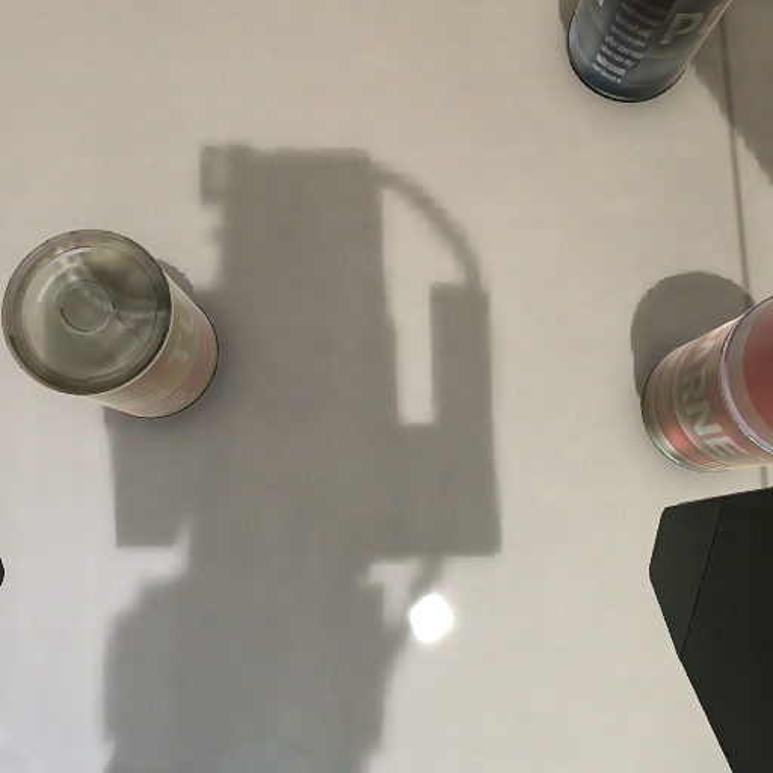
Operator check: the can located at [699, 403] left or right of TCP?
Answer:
right
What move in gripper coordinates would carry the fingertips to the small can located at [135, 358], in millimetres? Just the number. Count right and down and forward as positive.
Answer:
(-71, 60, 148)
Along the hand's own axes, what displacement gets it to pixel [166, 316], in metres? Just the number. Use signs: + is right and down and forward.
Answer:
(-0.06, 0.05, 0.16)
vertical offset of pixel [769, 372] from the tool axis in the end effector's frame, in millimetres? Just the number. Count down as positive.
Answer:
47
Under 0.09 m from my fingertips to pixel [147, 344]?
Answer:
nope
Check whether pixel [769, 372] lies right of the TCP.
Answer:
yep
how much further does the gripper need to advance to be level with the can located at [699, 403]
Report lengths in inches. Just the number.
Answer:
6
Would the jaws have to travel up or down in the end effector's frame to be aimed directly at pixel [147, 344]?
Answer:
down
